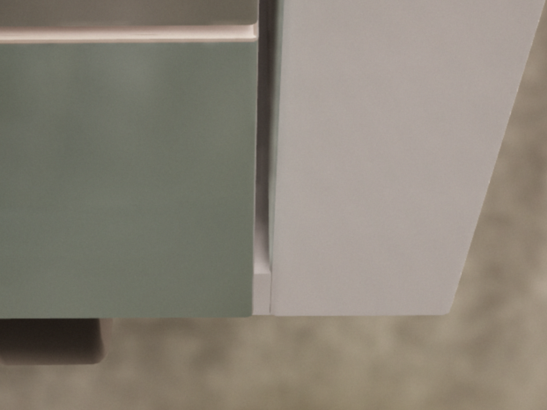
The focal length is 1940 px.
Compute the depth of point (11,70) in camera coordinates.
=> 12.1 inches from the camera.
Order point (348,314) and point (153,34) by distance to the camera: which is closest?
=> Looks like point (153,34).
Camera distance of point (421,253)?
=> Approximately 16.4 inches.
